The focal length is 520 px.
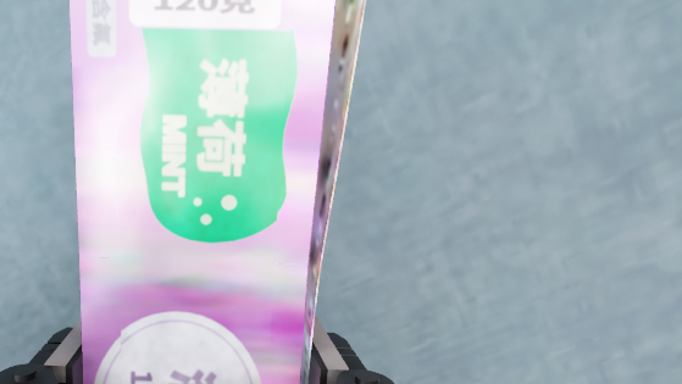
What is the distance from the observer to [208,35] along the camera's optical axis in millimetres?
107

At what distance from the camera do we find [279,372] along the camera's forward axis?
12.2cm

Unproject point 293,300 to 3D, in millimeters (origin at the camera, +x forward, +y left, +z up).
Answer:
(121, 12, -25)

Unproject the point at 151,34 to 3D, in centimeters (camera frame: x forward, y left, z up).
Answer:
(10.4, 4.0, 3.3)

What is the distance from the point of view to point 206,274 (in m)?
0.114

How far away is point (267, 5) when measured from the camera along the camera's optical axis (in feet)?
0.362

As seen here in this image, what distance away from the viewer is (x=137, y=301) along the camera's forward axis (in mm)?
110

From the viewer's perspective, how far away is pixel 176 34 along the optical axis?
0.106 metres

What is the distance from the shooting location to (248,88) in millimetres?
111

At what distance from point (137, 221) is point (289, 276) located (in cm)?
3.7

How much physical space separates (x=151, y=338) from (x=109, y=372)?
0.044ft

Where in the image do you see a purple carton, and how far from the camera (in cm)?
[190, 291], 11.3 cm

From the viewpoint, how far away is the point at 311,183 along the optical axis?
118 millimetres

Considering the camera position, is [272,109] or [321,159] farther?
[321,159]

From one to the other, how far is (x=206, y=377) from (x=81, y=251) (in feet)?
0.139
